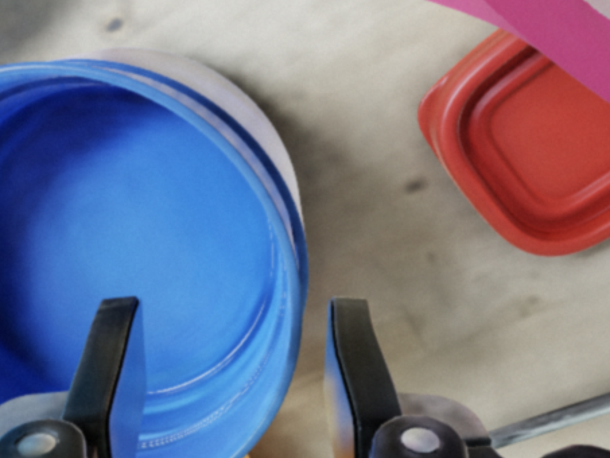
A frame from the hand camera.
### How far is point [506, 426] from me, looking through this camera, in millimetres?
Approximately 269 millimetres.

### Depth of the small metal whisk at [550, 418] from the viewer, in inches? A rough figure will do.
Around 10 inches.

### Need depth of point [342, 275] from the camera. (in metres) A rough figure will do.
Looks like 0.25 metres.

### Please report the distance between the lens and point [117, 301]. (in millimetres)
Close to 134 millimetres.

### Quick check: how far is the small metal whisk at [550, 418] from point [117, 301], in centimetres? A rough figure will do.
18 centimetres or so.

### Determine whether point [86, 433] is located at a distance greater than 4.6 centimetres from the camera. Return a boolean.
True

